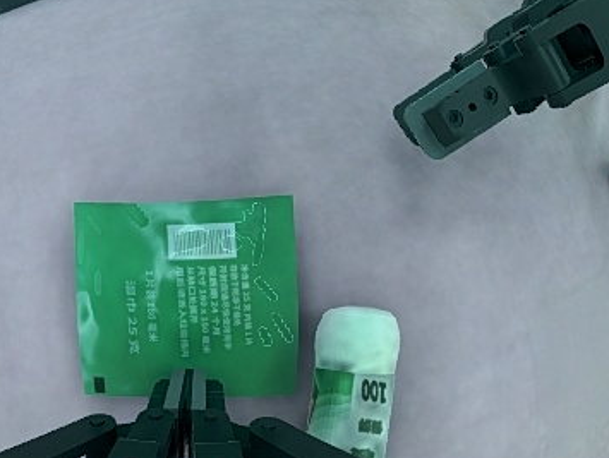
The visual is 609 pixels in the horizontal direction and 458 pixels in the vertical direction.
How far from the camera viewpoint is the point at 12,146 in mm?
171

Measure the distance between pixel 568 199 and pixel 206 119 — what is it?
25.0 cm

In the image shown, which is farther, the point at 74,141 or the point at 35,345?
the point at 74,141

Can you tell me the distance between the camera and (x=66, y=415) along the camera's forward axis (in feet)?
0.46

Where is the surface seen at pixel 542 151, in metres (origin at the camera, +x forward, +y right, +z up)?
(0.243, 0.176, 0.058)

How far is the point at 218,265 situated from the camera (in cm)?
15.2

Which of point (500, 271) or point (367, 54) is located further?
point (367, 54)

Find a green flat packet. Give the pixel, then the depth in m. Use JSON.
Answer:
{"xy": [232, 323], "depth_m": 0.155}

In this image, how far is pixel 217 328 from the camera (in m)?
0.15

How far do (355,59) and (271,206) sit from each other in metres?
0.13

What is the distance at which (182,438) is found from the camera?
0.371ft

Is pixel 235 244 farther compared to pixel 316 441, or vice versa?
pixel 235 244

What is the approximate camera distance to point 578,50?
0.11m

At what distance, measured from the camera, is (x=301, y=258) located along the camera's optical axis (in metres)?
0.18

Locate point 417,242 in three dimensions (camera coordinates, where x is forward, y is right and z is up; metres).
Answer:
(0.199, 0.060, -0.006)

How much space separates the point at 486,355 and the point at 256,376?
0.13m

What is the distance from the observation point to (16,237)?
158 millimetres

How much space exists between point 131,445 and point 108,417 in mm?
25
